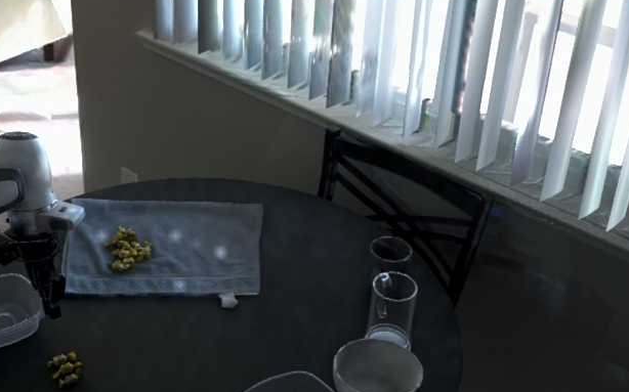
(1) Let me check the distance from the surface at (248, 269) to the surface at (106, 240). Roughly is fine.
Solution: Approximately 1 foot
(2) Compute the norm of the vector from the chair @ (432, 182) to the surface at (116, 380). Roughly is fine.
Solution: Approximately 3 feet
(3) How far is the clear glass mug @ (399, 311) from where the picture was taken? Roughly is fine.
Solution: Approximately 6 feet
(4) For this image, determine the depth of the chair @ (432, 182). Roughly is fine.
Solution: Approximately 8 feet
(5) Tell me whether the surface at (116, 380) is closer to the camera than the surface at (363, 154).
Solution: Yes
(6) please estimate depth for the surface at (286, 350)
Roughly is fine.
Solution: Approximately 6 feet
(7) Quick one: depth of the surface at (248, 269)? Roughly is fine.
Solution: Approximately 7 feet
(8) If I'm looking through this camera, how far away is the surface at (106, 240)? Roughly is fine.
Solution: Approximately 7 feet
